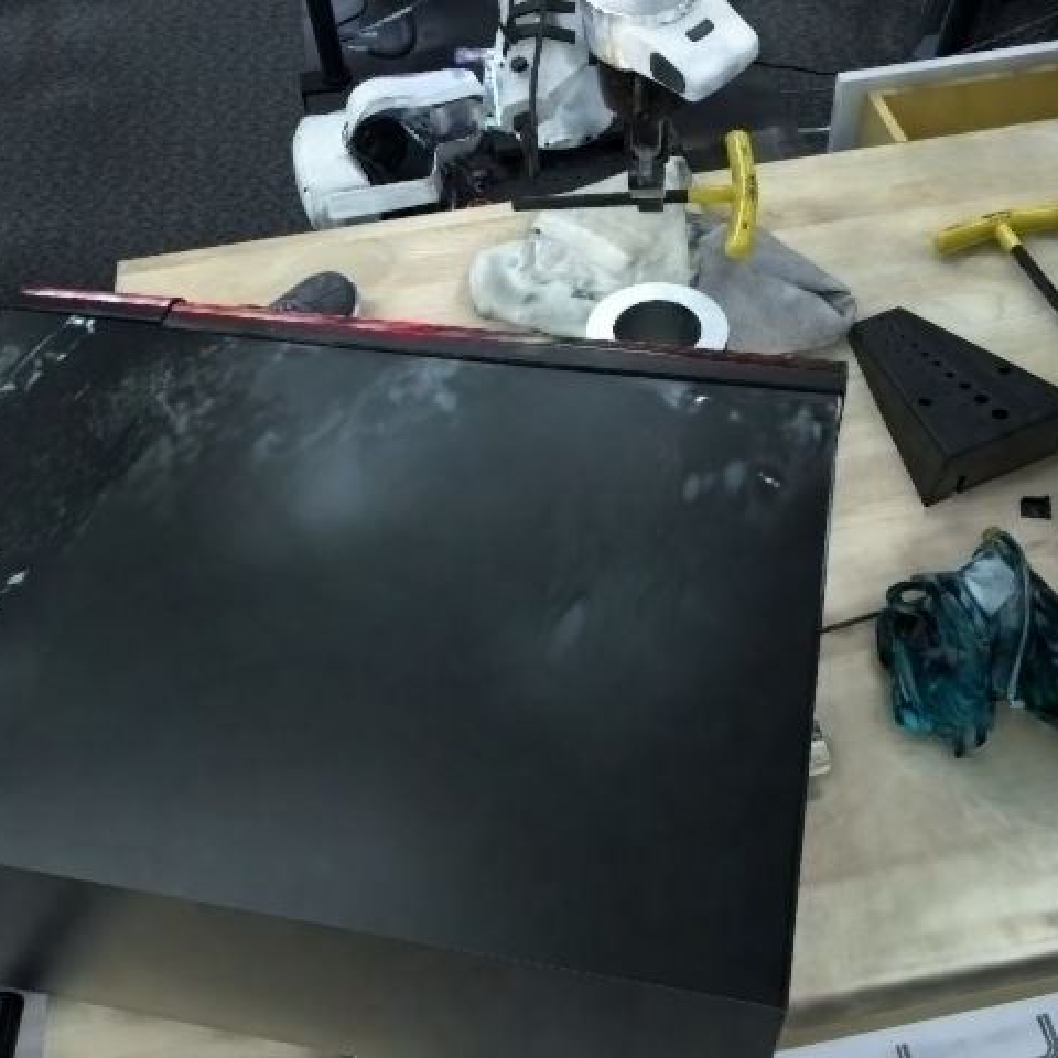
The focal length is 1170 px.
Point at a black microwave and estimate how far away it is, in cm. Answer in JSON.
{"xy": [329, 686], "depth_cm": 51.5}
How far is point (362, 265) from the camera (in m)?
1.131
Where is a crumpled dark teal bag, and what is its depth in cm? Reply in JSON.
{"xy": [966, 668], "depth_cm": 78.9}
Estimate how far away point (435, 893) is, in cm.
45.7
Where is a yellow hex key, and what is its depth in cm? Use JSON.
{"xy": [984, 228], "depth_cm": 109.2}
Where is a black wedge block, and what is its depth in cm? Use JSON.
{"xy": [959, 424], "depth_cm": 90.9}
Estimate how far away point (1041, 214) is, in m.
1.098
